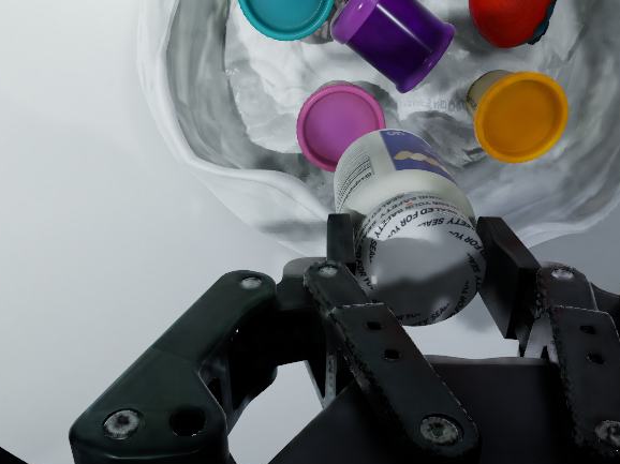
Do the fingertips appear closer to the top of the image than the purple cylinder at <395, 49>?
No.
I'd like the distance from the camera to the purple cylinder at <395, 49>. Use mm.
About 293 millimeters.
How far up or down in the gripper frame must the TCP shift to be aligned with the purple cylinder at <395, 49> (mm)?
The purple cylinder at <395, 49> is 42 millimeters up.
